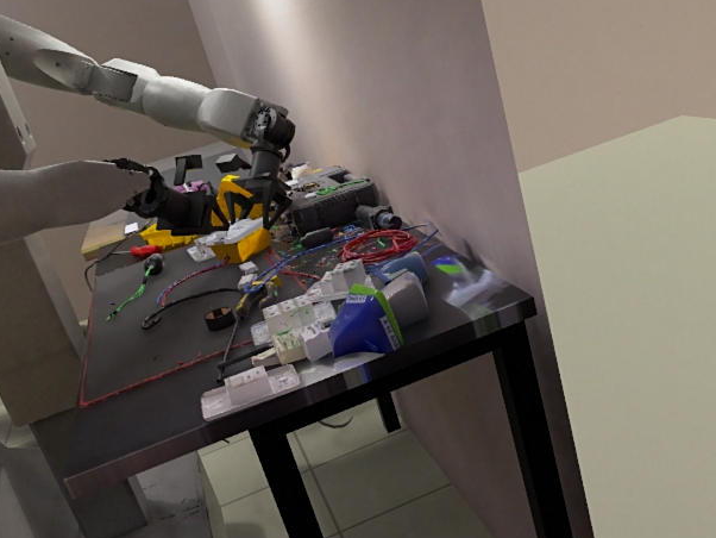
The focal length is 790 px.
* **the point at x=376, y=342 observed depth:** 0.94m.
* **farther target (the white plate at x=257, y=380, the point at x=376, y=62):** The point at x=376, y=62.
* **camera range to the point at x=403, y=471:** 2.00m.
* **the cream electrical module at x=284, y=351 depth (from camera):** 0.98m.
